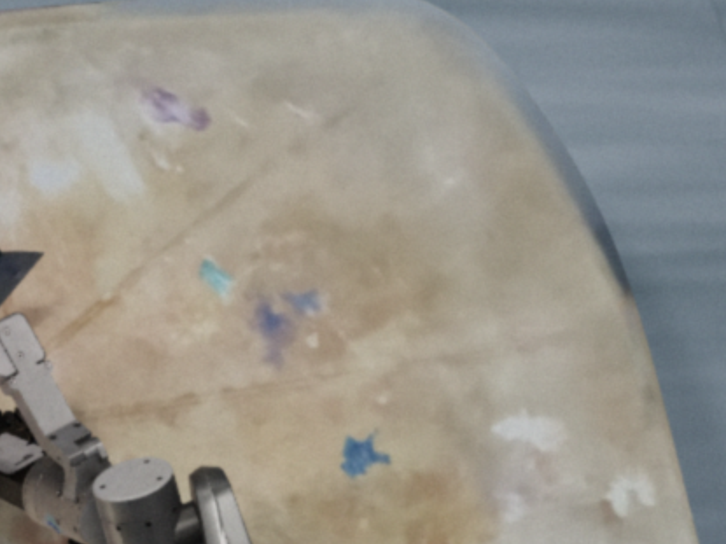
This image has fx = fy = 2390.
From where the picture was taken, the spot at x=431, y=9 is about 7.6 feet away.
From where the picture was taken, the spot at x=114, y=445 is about 6.5 feet away.
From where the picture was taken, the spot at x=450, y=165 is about 7.3 feet away.
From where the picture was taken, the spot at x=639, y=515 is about 6.9 feet away.
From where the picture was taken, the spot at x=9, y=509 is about 6.3 feet away.
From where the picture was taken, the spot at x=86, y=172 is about 6.9 feet away.
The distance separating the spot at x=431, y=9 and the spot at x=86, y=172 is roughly 1.4 feet.
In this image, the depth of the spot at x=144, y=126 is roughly 7.0 feet.
